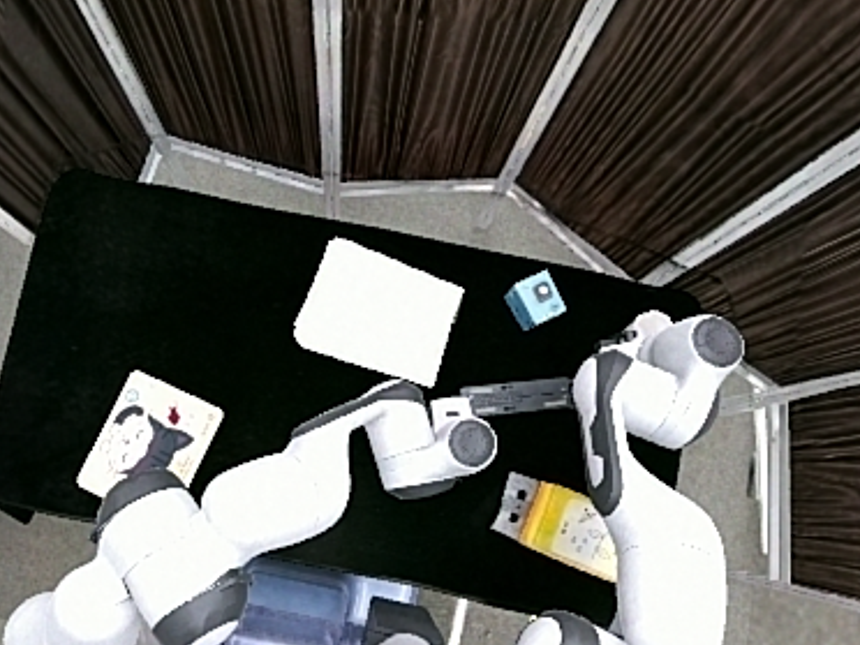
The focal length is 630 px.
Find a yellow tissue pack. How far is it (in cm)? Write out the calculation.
Pixel: (549, 528)
Edges: (551, 556), (577, 492)
Size in the image = √((577 − 551)² + (556 − 492)²) = 69 px
True size ≈ 13.0 cm
Depth = focal length × true size ÷ size in the image = 630 × 13.0 ÷ 69 = 118.7 cm
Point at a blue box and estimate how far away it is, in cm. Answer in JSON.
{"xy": [546, 301], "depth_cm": 124.9}
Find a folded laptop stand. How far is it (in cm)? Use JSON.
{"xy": [486, 405], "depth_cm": 128.8}
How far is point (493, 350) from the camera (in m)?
1.309
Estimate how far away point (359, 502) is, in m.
1.279
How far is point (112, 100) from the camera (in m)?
1.502
